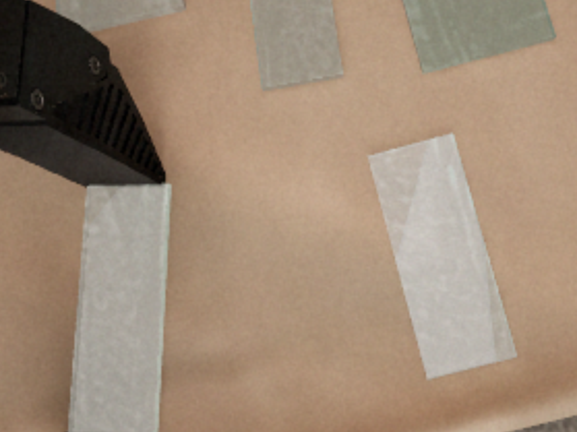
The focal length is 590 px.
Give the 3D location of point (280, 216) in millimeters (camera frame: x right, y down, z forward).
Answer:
(-2, 0, 191)

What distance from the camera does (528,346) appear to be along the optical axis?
170mm

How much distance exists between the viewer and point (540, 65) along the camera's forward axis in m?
0.183

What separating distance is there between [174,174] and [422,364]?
10.1 cm

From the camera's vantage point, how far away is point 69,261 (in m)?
0.202

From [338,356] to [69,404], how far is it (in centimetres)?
8.6

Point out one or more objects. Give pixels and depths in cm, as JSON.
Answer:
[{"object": "light grey tile", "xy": [118, 234], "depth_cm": 19.7}]

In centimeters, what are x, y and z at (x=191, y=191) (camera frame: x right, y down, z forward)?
(-3.1, -0.8, 19.8)

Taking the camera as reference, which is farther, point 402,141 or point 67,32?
point 402,141

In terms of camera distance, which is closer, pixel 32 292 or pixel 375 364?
pixel 375 364

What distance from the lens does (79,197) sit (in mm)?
205

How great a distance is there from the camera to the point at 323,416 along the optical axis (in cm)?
17.8

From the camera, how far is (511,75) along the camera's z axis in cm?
18.4

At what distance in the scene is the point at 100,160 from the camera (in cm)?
16.9

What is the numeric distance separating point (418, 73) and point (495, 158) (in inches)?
1.48

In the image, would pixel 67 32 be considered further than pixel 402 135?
No

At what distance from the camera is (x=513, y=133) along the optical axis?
7.12 inches

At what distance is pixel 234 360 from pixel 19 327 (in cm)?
7.2
